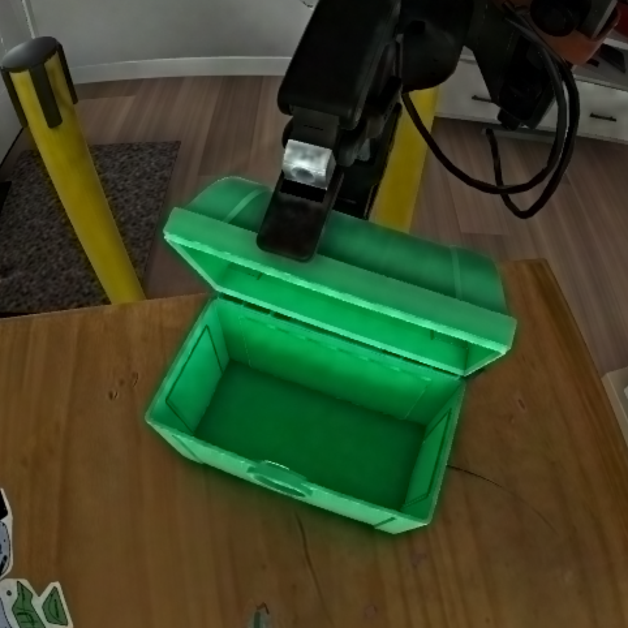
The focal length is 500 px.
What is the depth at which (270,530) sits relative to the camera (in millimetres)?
255

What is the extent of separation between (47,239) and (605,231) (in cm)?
201.6

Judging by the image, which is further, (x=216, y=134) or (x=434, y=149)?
(x=216, y=134)

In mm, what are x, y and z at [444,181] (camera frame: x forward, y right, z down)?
(1754, 475, -485)

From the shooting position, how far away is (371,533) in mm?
255

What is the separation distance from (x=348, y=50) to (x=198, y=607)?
26.4 cm

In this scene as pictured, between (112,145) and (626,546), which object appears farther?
(112,145)

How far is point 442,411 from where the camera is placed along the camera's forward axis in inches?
10.21

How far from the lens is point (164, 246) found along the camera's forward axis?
1.541m

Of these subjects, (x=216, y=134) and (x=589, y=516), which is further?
(x=216, y=134)

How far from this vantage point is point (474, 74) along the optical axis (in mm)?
1642

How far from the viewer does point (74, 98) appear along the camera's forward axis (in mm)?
530

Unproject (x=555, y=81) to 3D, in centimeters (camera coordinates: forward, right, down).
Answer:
(21.2, 11.9, -11.7)

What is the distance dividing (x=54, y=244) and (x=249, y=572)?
5.167 feet

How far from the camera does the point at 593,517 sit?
0.256m

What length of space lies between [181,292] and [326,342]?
1.264 m

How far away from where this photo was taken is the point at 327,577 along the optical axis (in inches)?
9.51
